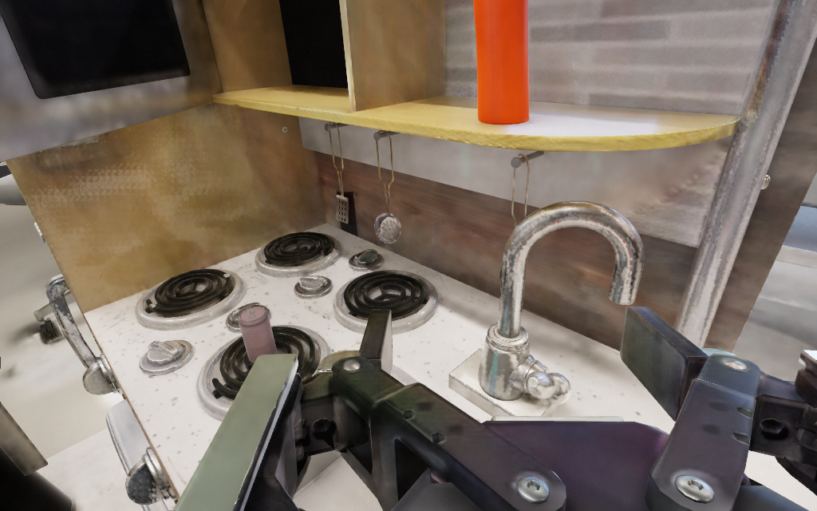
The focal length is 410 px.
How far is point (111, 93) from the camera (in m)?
0.397
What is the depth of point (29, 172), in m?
0.464
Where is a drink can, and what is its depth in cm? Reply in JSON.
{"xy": [257, 332], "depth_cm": 39.4}
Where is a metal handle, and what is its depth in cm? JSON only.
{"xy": [54, 286], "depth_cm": 54.7}
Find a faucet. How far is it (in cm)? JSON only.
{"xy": [629, 257], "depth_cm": 29.2}
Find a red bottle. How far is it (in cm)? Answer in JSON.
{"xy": [502, 44], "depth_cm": 26.4}
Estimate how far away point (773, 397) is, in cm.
10.2
